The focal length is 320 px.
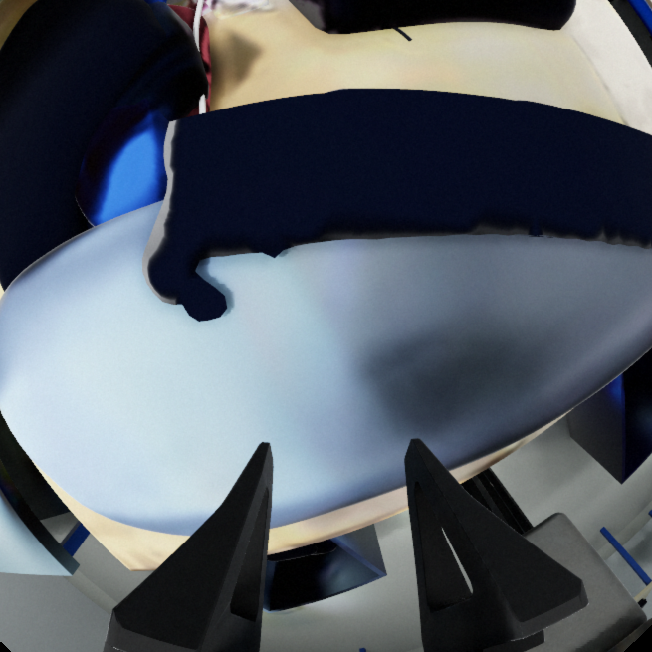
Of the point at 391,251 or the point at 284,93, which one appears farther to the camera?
the point at 284,93

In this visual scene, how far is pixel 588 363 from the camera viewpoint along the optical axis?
0.18 metres

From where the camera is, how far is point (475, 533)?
58 mm

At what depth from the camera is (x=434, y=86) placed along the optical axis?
233 mm

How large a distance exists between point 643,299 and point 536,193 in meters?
0.15

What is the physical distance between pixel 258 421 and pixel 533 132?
0.815 feet

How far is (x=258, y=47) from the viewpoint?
8.67 inches

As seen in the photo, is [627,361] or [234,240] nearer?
[234,240]

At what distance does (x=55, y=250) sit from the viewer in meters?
0.17

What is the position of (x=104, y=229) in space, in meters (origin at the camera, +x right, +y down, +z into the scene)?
(-0.145, -0.061, 0.165)

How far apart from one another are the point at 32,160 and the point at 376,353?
0.34 meters

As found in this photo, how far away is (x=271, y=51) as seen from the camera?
222 millimetres

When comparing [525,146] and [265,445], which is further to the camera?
[525,146]

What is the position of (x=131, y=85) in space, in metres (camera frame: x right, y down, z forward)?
(-0.162, -0.199, 0.176)

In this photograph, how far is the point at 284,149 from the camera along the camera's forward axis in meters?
0.15

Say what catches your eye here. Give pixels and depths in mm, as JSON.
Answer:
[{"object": "white cord", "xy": [196, 20], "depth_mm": 189}, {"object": "dark navy garment", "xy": [31, 176], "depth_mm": 179}, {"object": "dark navy fabric", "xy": [383, 189], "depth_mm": 150}]

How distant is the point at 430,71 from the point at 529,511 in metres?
1.93

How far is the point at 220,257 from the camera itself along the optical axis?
0.16 m
